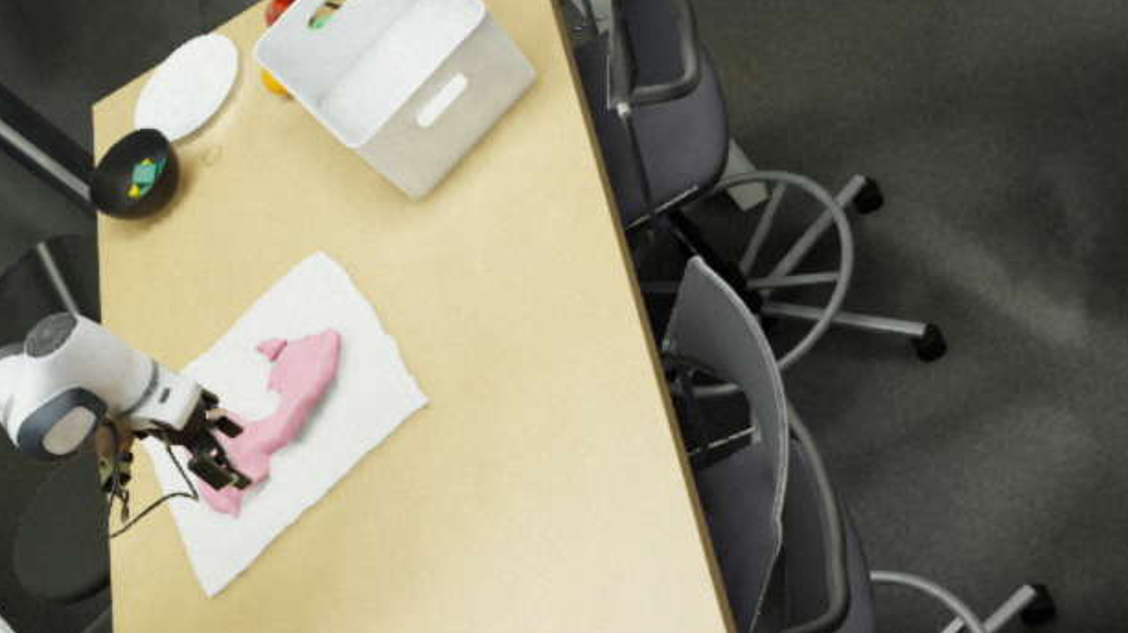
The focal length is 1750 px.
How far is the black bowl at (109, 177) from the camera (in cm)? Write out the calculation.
Real size ≈ 17.3 cm
Opposite edges: (102, 213), (171, 143)
Size in pixels = √((171 - 102)² + (213 - 143)²) = 98 px
Depth = focal length · real size / size in pixels = 1750 · 17.3 / 98 = 308.9 cm
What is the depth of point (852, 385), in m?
3.408
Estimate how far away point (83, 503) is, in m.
3.537
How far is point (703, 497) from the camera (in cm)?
250.8
